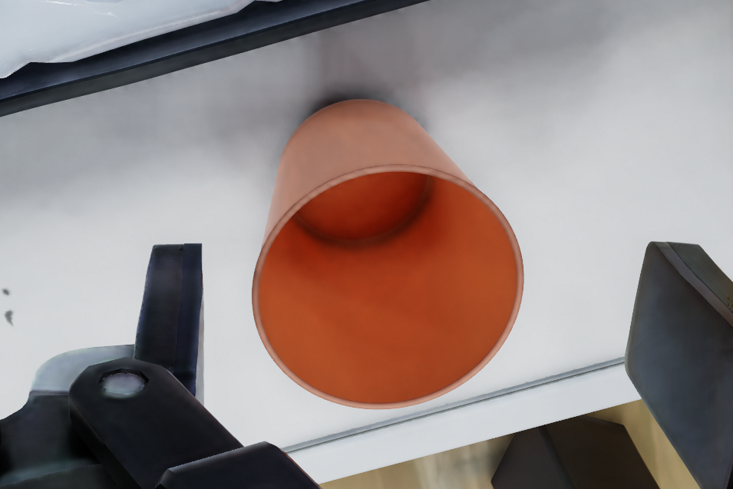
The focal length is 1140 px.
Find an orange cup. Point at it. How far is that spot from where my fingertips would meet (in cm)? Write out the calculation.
Where the fingertips would meet: pixel (411, 287), depth ≈ 17.4 cm
Orange cup: pixel (354, 228), depth ≈ 22.2 cm
Ahead = object depth − fingertip depth = 22.2 − 17.4 = 4.8 cm
Right of the fingertips ≈ -0.4 cm
Down from the fingertips ≈ -1.3 cm
Distance = √(ahead² + right² + down²) = √(4.8² + (-0.4)² + (-1.3)²) = 5.0 cm
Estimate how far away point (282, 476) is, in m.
0.100
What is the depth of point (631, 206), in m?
0.222
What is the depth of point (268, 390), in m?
0.240
